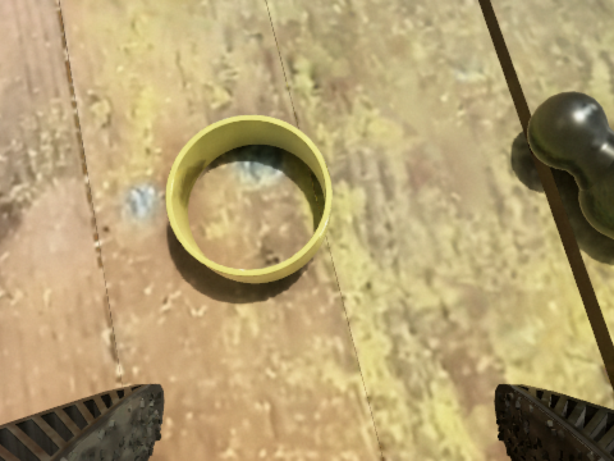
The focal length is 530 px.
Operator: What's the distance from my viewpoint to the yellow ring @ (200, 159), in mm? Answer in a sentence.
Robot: The yellow ring @ (200, 159) sits 179 mm from the camera.
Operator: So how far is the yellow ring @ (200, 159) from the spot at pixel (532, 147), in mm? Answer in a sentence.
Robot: The distance of the yellow ring @ (200, 159) from the spot at pixel (532, 147) is about 111 mm.
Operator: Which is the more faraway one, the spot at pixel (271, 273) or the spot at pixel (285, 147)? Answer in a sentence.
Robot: Of the spot at pixel (271, 273) and the spot at pixel (285, 147), the one sitting further away is the spot at pixel (285, 147).
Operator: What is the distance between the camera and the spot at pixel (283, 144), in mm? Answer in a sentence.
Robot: From the look of it, the spot at pixel (283, 144) is 183 mm from the camera.
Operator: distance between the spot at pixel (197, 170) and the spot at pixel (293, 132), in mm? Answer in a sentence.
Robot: Measured point to point, the spot at pixel (197, 170) and the spot at pixel (293, 132) are 38 mm apart.
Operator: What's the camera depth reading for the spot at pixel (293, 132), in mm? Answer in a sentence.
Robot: In camera coordinates, the spot at pixel (293, 132) has a depth of 167 mm.
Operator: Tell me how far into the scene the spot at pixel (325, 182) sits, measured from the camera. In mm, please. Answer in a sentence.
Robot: The distance from the camera to the spot at pixel (325, 182) is 165 mm.
